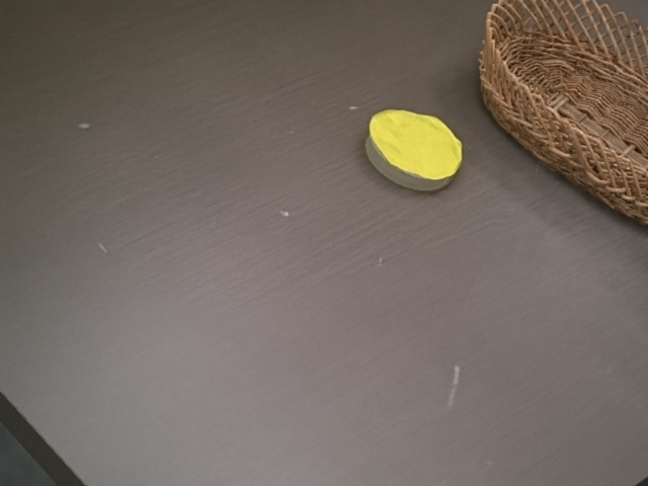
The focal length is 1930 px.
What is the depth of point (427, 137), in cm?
176.9
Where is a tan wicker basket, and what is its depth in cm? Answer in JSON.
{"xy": [564, 142], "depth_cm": 179.2}
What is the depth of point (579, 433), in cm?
158.1
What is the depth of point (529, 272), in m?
1.709
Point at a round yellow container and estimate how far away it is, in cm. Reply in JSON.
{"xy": [425, 141], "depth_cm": 176.2}
